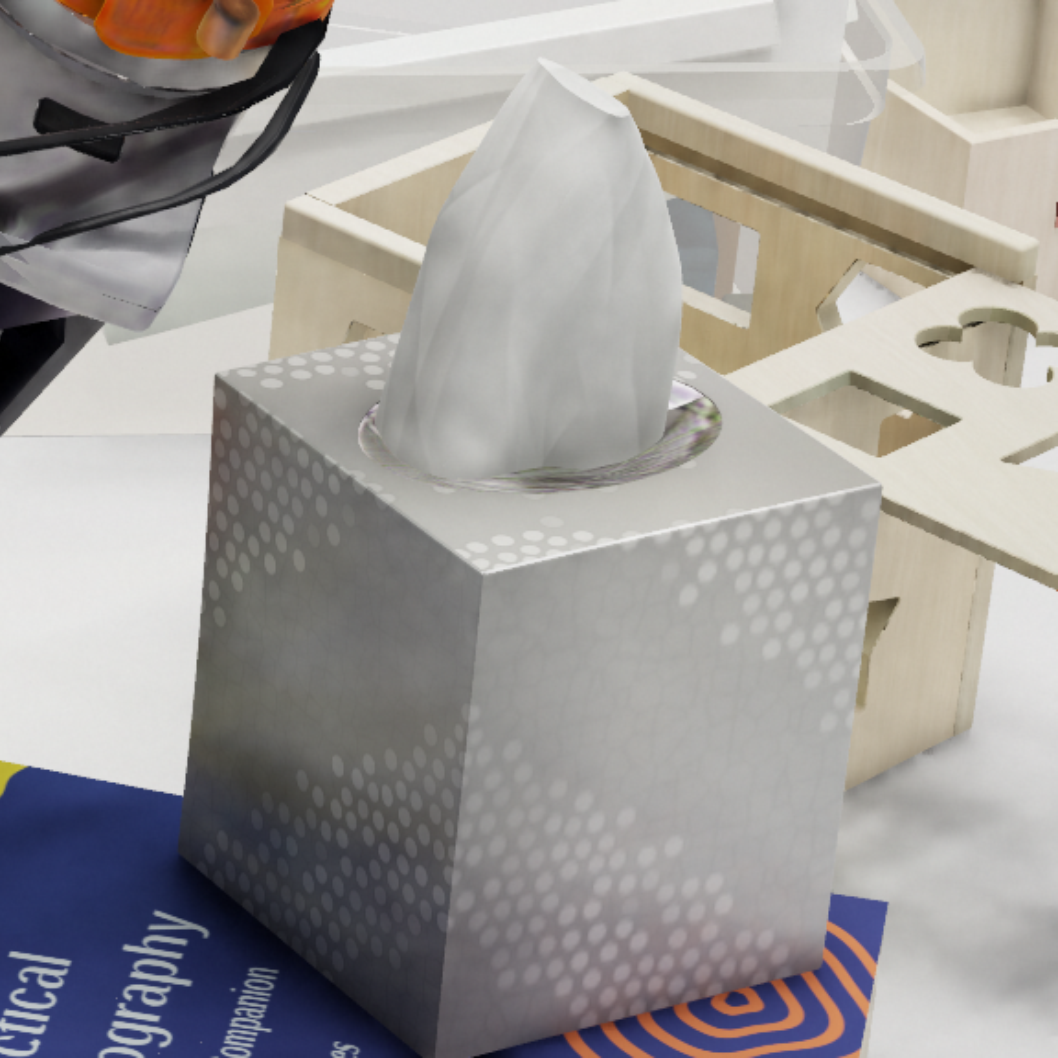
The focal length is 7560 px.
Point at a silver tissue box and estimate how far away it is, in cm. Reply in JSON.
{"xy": [458, 807], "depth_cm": 170.8}
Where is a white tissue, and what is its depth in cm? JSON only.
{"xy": [542, 364], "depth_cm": 172.8}
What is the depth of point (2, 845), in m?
1.819
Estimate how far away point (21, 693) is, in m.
1.986
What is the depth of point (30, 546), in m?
2.063
